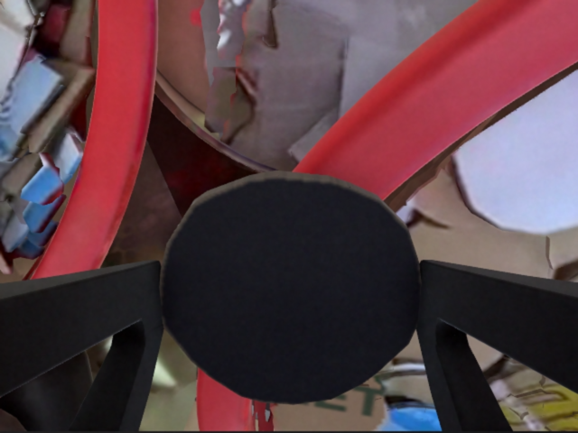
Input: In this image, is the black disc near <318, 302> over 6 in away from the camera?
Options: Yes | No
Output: No
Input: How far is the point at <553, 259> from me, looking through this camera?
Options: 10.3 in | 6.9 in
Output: 6.9 in
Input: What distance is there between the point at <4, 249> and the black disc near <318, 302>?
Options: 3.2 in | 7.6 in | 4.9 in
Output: 7.6 in
